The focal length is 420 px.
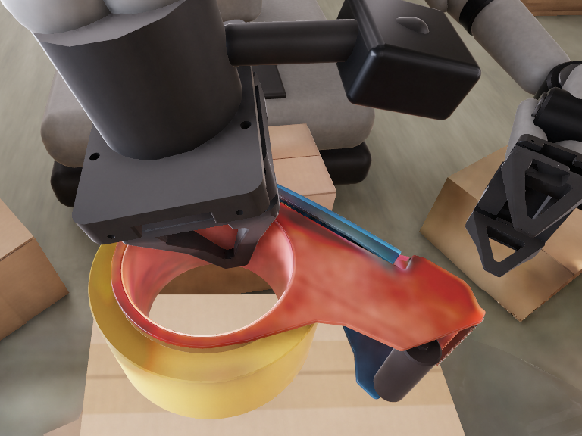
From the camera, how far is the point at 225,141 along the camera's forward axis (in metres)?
0.145

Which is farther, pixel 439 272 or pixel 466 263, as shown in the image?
pixel 466 263

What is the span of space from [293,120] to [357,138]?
0.104 metres

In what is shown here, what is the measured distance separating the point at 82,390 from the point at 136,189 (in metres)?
0.460

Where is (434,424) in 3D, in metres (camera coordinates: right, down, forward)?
(0.098, 0.142, 0.299)

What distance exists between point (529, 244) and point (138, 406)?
1.192ft

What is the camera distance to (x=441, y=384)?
31.9 cm

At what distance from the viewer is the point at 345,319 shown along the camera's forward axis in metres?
0.168

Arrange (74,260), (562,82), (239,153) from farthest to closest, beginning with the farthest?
(74,260), (562,82), (239,153)

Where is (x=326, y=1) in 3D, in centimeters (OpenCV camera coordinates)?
(10.3, -63.3, 124.7)

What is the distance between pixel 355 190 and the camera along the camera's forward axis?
2.483 feet

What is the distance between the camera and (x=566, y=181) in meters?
0.363

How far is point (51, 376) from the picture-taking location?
49.8 centimetres

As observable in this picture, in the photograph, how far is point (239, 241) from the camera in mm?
202

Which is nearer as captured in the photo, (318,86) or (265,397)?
(265,397)

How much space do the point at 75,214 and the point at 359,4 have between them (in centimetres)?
12.0

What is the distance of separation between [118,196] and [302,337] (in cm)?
8.8

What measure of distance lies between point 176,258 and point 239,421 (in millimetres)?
132

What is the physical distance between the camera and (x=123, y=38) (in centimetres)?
10.9

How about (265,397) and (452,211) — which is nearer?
(265,397)

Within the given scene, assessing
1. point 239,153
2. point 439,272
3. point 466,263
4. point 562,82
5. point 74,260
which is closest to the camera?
point 239,153

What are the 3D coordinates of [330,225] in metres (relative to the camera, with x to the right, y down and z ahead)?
(0.018, 0.004, 0.199)

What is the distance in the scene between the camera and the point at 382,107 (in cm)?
15.0
